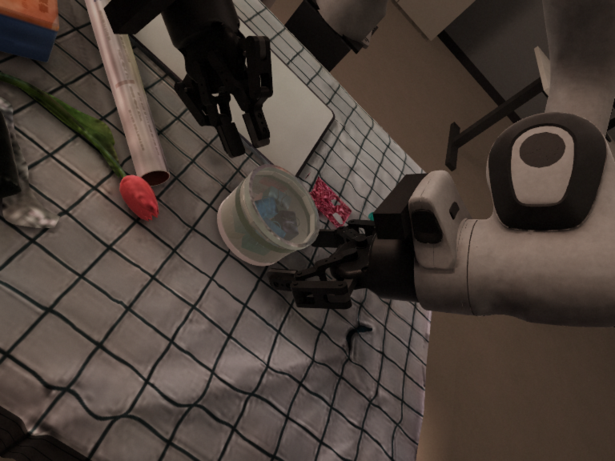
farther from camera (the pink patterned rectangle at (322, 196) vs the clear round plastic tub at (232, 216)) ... the pink patterned rectangle
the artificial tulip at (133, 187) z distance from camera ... 41.0 cm
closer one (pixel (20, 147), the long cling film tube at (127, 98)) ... pixel (20, 147)
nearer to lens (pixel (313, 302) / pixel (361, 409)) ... pixel (313, 302)
